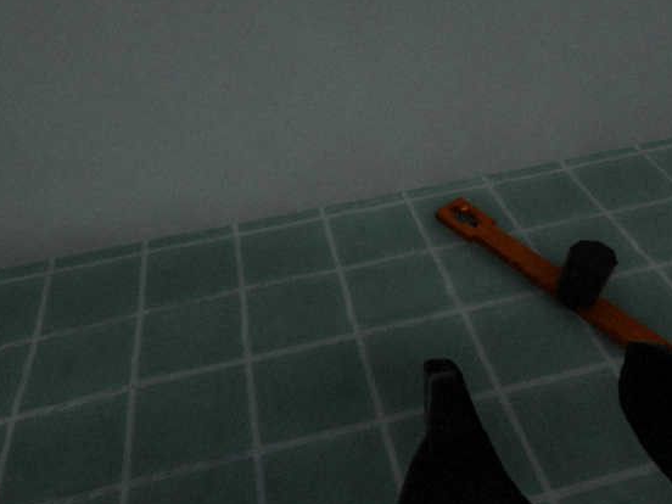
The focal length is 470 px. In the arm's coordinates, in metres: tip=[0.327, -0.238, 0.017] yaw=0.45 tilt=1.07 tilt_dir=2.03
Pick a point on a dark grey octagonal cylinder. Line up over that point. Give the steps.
Dark grey octagonal cylinder: pixel (584, 269)
Going straight down, the gripper lands at: (498, 464)
Offset right in the image ≈ 0.044 m
Offset up in the image ≈ 0.060 m
Image right, in the arm's axes = (cos(yaw), sin(yaw)) = (cos(0.45), sin(0.45)) = (0.900, 0.435)
Image up, in the arm's axes = (-sin(yaw), cos(yaw)) = (-0.435, 0.900)
Move = offset right × image right + offset up × image up = 0.044 × (0.900, 0.435) + 0.060 × (-0.435, 0.900) = (0.013, 0.073) m
Target = tip + move = (0.327, -0.238) + (0.013, 0.073) = (0.340, -0.165) m
Length of the move = √(0.013² + 0.073²) = 0.074 m
Lined up to begin with (within 0.02 m)? 0.074 ≥ 0.02, so no
